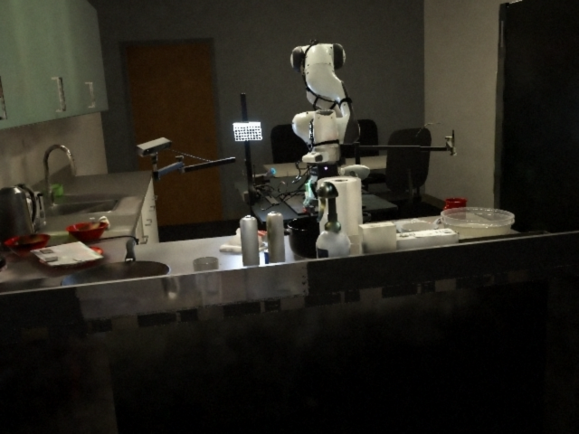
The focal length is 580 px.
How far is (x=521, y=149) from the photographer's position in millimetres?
2246

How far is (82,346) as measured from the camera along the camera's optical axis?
2.34m

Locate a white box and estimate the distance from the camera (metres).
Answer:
(374, 235), 1.662 metres

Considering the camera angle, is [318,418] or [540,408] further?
[540,408]

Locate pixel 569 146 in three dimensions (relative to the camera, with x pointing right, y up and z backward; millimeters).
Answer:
(944, 239, -1961)

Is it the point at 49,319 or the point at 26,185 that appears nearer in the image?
the point at 49,319

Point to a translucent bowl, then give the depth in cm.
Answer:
(471, 213), 226.9 cm

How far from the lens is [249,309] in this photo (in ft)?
5.29

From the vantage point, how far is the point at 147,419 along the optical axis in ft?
5.84

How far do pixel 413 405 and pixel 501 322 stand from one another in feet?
1.32

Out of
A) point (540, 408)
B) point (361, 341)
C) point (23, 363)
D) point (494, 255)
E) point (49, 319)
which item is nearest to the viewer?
point (49, 319)

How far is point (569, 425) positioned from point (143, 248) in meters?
1.63

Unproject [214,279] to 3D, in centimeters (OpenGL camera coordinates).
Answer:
(-20.5, -17.2, -159.6)

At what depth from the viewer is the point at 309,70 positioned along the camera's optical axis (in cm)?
218.6

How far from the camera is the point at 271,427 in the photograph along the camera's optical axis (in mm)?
1863

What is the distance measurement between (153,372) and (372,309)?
0.70 meters

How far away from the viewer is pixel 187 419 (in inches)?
71.05

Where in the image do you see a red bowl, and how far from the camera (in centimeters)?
[39, 242], 221.7 centimeters

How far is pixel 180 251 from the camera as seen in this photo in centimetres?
217.8

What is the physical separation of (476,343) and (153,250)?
47.58 inches
